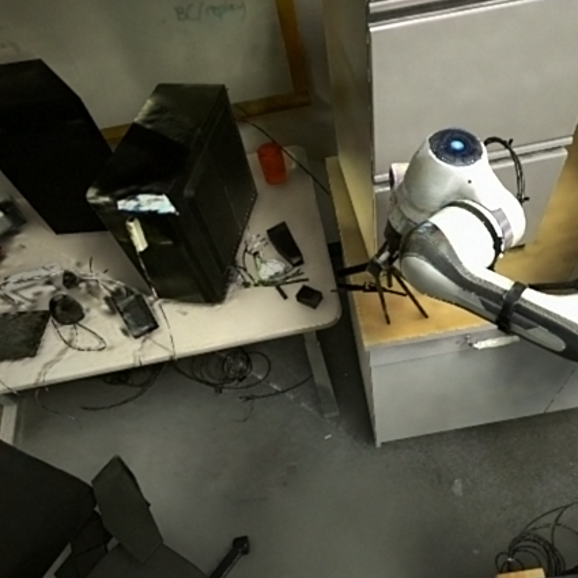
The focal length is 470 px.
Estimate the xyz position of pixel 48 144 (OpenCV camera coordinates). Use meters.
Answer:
(-0.649, -0.398, 1.347)

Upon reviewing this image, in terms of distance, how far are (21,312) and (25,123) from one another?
1.793ft

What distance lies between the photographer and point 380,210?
35.95 inches

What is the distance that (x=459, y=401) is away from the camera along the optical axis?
1457 millimetres

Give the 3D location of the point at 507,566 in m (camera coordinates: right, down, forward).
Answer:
(0.709, 0.887, 1.514)

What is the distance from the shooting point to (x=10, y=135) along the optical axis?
132.7 cm

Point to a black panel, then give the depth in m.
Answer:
(38, 155), 1.382 m

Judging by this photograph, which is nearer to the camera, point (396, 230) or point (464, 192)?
point (464, 192)

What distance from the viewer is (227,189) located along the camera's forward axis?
53.13 inches

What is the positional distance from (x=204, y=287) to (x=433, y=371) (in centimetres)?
66.1

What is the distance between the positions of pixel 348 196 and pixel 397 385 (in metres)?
0.542

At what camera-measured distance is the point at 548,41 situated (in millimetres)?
663

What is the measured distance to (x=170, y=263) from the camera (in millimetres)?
1260

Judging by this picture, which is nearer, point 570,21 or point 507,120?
point 570,21

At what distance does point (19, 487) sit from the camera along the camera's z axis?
1189 millimetres

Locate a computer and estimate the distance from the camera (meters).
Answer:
[167,196], 1.071 meters

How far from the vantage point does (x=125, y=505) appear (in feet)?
4.231

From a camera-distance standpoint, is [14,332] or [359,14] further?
[14,332]

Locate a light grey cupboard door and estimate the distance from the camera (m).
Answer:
(456, 378), 1.307 m

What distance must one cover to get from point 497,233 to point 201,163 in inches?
32.53
